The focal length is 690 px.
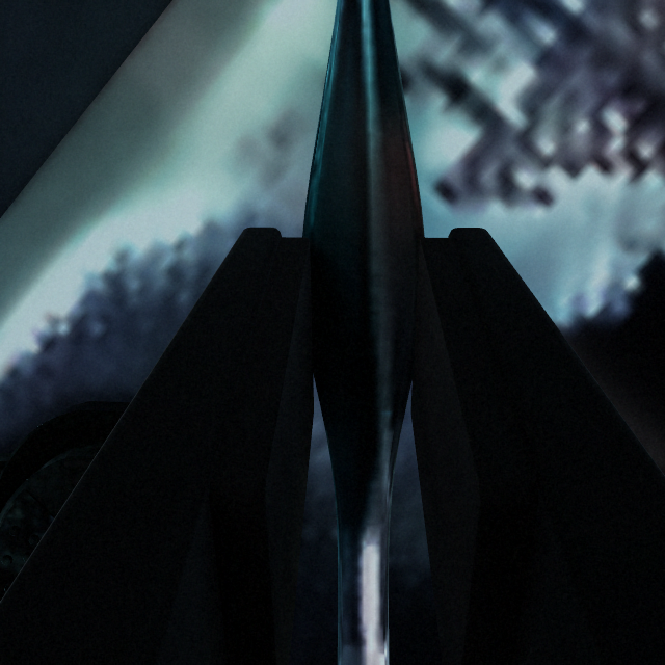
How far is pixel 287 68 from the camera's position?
0.358 feet

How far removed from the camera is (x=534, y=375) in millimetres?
45

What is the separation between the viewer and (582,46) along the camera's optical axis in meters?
0.11

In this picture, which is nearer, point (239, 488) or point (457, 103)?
point (239, 488)

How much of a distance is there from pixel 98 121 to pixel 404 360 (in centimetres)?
6.8

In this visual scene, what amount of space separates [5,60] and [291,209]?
0.05 m

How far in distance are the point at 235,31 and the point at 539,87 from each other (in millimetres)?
49

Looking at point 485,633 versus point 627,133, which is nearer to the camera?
point 485,633

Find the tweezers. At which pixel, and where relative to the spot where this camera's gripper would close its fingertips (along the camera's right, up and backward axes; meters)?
(350, 215), offset (-0.002, 0.012, 0.004)

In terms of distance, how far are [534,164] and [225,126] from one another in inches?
1.98

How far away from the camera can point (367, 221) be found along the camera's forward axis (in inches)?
2.92

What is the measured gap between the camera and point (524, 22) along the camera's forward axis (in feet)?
0.35

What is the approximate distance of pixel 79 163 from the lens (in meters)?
0.11

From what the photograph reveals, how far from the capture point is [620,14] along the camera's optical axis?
10.7 cm

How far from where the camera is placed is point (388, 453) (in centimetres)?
8.0

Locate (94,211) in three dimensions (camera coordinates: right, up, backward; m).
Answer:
(-0.039, 0.020, -0.114)

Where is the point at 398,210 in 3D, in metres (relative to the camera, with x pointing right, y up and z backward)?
(0.007, 0.013, -0.074)

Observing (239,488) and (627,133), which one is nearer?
(239,488)
